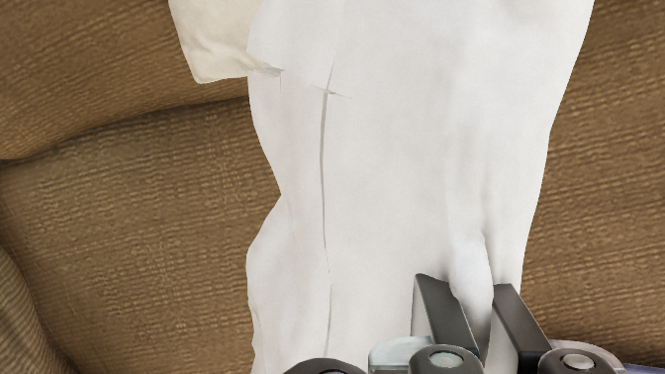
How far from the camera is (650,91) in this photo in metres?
0.43

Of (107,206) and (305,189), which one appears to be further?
(107,206)

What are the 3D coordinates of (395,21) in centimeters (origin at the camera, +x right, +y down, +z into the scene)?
(1.3, -3.6, 16.2)

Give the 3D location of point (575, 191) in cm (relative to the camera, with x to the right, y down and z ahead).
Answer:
(14.2, 0.3, 44.1)

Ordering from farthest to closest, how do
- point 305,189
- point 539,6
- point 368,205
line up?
1. point 305,189
2. point 368,205
3. point 539,6

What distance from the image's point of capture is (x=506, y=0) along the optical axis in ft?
0.50

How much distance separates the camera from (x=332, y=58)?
0.579ft

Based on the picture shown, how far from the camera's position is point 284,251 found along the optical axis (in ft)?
0.81

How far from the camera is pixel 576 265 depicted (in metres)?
0.45

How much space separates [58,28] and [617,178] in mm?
328

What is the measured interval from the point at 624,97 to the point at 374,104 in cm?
30.9

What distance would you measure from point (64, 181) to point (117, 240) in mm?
50

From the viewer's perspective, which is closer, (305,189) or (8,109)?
(305,189)

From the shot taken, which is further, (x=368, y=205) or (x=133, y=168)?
(x=133, y=168)

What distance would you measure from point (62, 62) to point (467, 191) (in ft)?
1.09

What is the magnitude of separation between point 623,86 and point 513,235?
308mm

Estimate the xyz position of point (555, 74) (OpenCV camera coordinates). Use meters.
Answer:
(0.044, -0.022, 0.150)

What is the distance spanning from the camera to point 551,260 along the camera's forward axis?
0.45 metres

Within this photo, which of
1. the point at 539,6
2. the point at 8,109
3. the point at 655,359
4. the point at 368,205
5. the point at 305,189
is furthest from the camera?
the point at 655,359

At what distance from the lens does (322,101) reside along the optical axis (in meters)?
0.18

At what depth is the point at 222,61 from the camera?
355mm

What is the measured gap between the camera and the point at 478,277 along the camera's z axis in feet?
0.49

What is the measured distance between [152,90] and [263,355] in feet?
0.79
